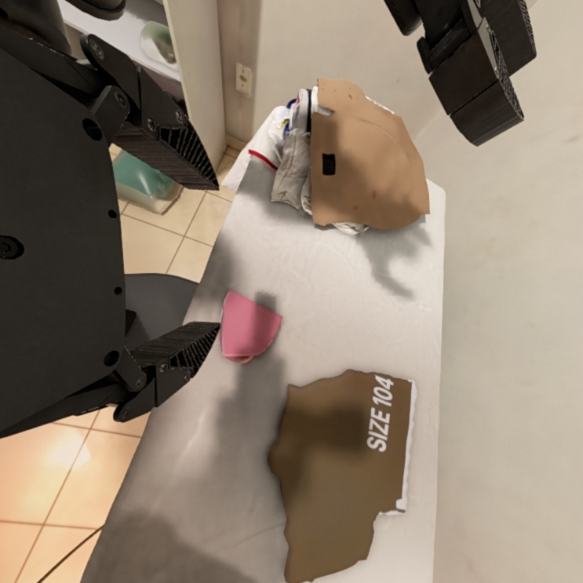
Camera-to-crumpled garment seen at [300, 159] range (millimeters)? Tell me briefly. It's roughly 343 mm from the lens.
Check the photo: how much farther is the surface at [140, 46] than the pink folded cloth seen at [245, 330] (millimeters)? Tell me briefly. The surface at [140, 46] is 556 mm farther back.
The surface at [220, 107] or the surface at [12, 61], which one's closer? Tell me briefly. The surface at [12, 61] is closer to the camera.
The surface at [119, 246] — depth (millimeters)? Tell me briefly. Somewhere near 67 mm.
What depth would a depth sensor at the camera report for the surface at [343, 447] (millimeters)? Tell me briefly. That's 290 mm.
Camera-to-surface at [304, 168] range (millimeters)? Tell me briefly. About 353 mm.
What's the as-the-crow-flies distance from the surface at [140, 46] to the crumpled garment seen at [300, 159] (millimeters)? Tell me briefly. Roughly 1145 mm.
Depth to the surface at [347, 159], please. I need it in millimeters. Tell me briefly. Approximately 341 mm.
